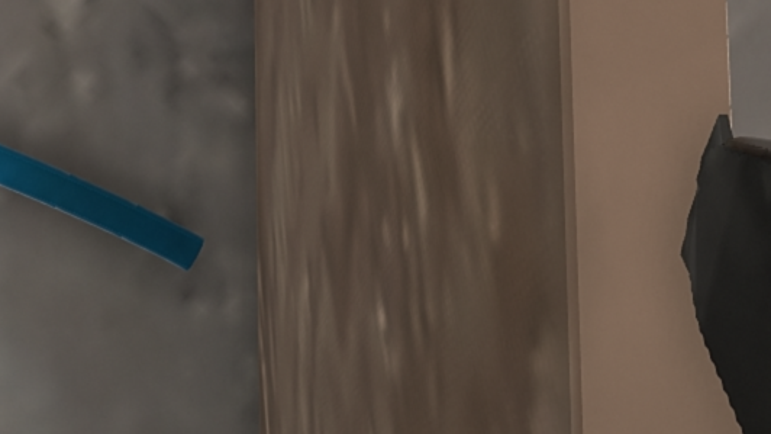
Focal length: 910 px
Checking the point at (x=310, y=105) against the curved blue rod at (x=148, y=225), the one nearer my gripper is the point at (x=310, y=105).
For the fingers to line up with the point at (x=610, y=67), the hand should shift 3.4 centimeters to the right.
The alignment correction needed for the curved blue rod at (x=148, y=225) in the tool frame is 3.4 centimeters to the left and 9.2 centimeters down.
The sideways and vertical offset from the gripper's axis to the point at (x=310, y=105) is 0.7 centimeters to the right and 4.3 centimeters down.
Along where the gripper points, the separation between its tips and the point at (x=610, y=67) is 2.1 centimeters.
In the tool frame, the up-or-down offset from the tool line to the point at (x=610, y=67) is 0.4 centimeters up.
